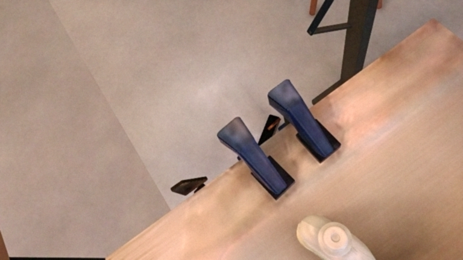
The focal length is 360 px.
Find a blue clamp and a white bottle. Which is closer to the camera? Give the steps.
Blue clamp: at (305, 123), depth ≈ 29.7 cm
White bottle: at (331, 245), depth ≈ 20.5 cm
Comparison: 20.5 < 29.7
Closer to the camera: white bottle
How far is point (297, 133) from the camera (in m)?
0.321
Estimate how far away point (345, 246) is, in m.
0.204
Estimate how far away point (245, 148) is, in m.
0.292
